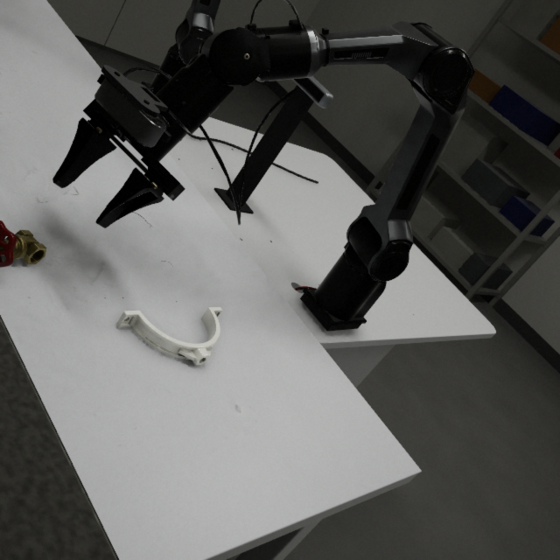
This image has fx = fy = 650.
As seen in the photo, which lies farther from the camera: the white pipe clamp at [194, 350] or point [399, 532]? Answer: point [399, 532]
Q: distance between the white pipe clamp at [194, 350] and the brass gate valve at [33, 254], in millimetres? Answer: 204
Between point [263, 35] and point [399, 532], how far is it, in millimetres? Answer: 1619
